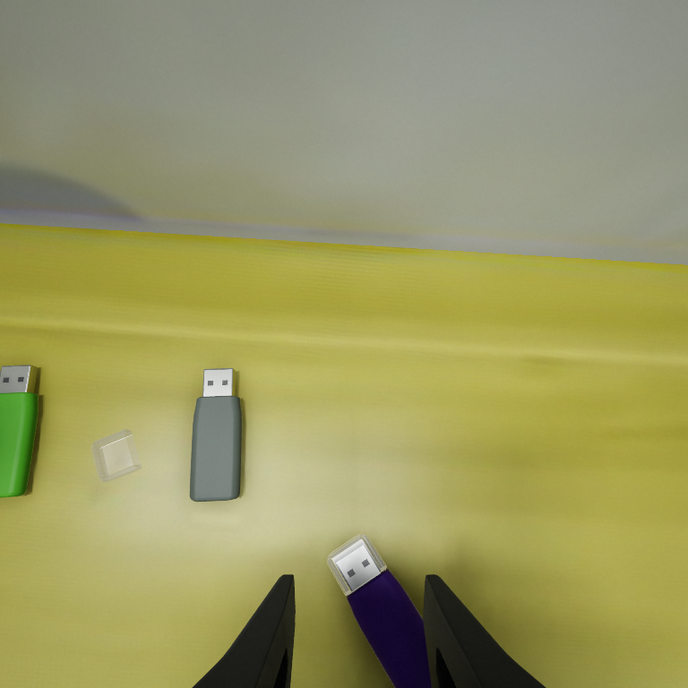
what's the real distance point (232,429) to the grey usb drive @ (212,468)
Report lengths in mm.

16 millimetres

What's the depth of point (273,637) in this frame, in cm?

8.1 centimetres

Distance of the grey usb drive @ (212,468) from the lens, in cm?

16.6 centimetres

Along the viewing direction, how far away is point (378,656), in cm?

15.1 centimetres

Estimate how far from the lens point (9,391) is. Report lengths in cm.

17.5 centimetres

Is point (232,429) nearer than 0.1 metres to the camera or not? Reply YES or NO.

NO

